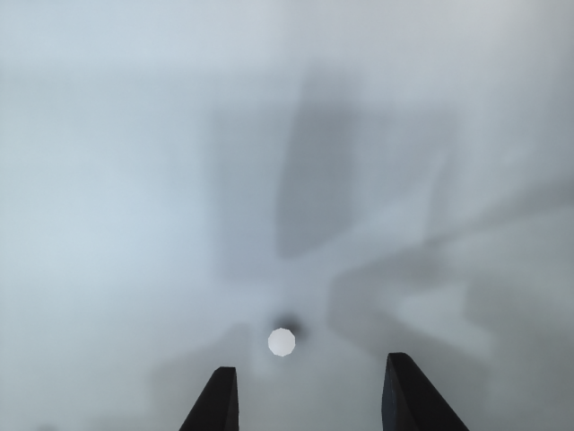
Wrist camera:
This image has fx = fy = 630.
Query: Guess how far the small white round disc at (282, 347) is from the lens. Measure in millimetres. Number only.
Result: 127
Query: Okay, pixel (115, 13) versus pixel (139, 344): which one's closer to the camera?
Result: pixel (115, 13)
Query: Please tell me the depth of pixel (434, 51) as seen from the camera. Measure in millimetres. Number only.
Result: 101
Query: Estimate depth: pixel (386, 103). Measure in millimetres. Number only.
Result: 106
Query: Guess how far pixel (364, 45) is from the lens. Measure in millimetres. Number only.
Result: 101
